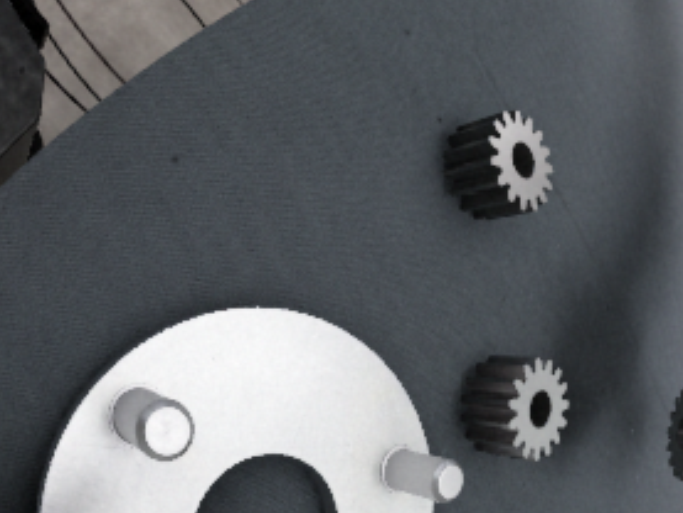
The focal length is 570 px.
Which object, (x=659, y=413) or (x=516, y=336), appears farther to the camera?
(x=659, y=413)

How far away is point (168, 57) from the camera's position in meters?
0.162

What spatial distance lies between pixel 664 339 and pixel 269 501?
0.300 metres

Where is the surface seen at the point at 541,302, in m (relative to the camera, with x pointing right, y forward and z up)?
(0.094, 0.255, -0.021)

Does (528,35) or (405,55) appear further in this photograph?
(528,35)

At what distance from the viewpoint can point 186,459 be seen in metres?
0.144

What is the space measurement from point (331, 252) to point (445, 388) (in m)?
0.072

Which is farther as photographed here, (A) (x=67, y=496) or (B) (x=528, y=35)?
(B) (x=528, y=35)

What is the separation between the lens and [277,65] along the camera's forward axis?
7.25 inches

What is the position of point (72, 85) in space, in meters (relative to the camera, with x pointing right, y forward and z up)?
(-0.518, 0.971, 0.329)

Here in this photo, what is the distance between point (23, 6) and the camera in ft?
2.113

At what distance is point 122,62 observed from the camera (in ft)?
3.382

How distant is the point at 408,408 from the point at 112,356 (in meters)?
0.101

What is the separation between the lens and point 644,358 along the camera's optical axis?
318mm

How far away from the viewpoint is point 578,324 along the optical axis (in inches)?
10.76

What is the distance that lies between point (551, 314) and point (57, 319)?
21.5 centimetres

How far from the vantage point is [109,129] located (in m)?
0.150
